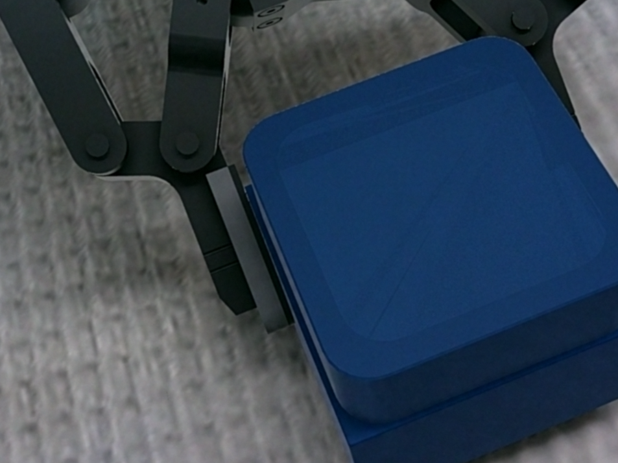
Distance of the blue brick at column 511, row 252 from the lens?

17.4cm

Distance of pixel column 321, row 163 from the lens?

18.9cm

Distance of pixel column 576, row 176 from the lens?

18.0cm

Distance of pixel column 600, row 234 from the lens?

17.4cm

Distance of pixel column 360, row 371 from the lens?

16.7cm

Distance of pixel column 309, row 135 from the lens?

19.3cm

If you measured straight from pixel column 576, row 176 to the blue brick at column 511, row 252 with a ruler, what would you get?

2.0cm

